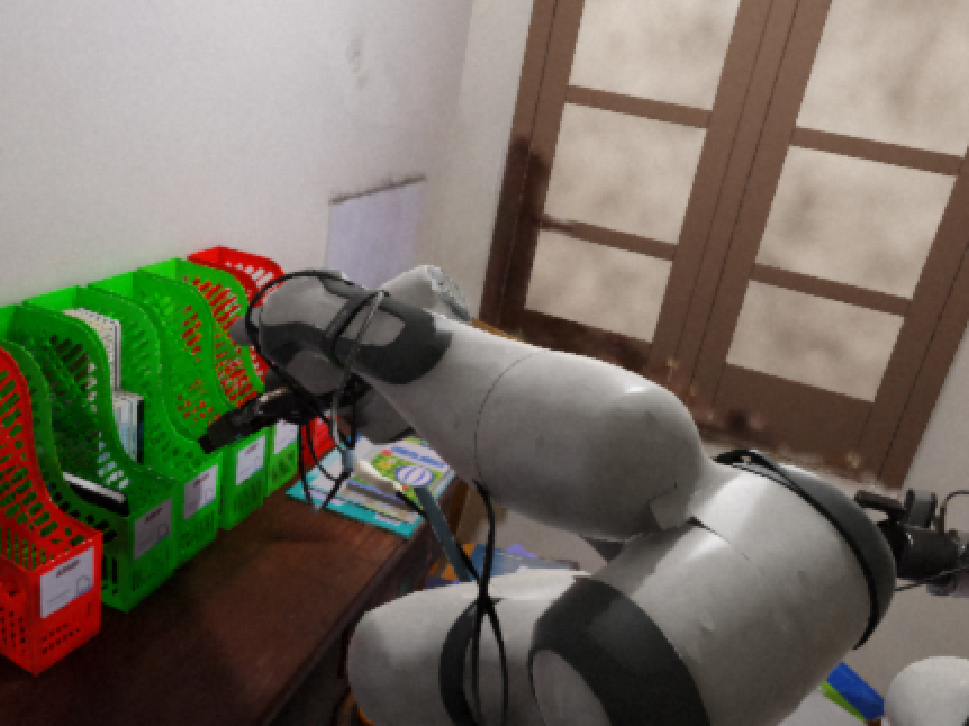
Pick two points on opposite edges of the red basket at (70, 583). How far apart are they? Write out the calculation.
Real span ≈ 32.8 cm
Edge pixels: (3, 348), (25, 669)
Span in pixels = sqrt((25 - 3)^2 + (669 - 348)^2) = 322 px
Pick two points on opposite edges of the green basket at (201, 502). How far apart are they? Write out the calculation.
Real span ≈ 37.6 cm
Edge pixels: (72, 287), (215, 537)
Span in pixels = sqrt((215 - 72)^2 + (537 - 287)^2) = 288 px
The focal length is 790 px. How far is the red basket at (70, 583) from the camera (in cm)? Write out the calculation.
Distance from the camera = focal length * real span / span in pixels = 790 * 32.8 / 322 = 80.5 cm
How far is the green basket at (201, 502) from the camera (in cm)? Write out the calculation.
Distance from the camera = focal length * real span / span in pixels = 790 * 37.6 / 288 = 103.1 cm
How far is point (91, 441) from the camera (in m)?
0.975
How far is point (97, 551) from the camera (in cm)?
82.3
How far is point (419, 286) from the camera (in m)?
0.750
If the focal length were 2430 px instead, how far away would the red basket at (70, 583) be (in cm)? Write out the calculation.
Distance from the camera = focal length * real span / span in pixels = 2430 * 32.8 / 322 = 247.5 cm
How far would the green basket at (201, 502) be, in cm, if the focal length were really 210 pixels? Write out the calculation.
Distance from the camera = focal length * real span / span in pixels = 210 * 37.6 / 288 = 27.4 cm
